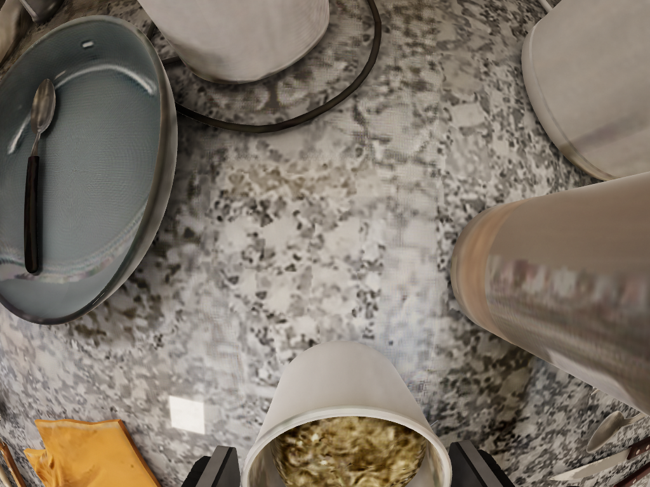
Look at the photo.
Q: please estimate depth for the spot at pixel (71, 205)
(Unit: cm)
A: 16.7 cm.
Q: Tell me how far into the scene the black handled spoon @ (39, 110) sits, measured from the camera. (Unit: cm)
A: 16.0 cm.
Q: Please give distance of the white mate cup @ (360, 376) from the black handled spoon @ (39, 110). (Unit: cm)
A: 27.0 cm.
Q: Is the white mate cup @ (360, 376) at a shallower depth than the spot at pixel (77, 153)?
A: Yep.
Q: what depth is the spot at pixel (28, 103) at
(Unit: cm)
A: 15.7 cm.
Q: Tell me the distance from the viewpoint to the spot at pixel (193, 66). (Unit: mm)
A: 155 mm.
